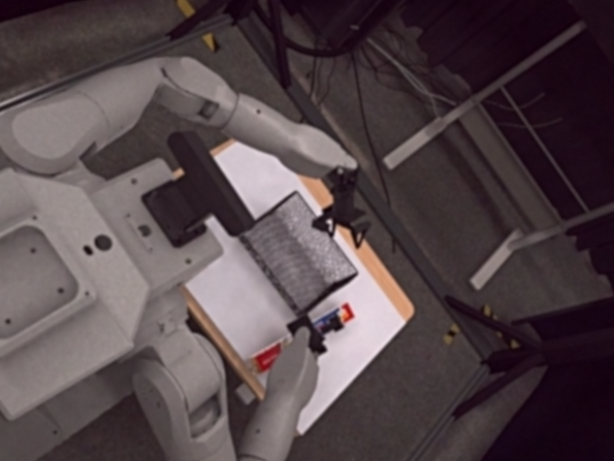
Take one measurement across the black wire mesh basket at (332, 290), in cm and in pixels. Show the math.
Real size ~ 31.4 cm
Edge pixels: (265, 212), (328, 296)
Size in pixels = sqrt((328 - 265)**2 + (296 - 212)**2) = 105 px
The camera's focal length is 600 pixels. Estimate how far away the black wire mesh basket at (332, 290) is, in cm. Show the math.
Depth = focal length * real size / size in pixels = 600 * 31.4 / 105 = 179.4 cm
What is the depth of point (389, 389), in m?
2.622
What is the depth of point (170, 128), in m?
2.445
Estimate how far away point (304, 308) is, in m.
1.790
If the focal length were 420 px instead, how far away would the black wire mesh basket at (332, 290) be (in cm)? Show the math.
Depth = focal length * real size / size in pixels = 420 * 31.4 / 105 = 125.6 cm
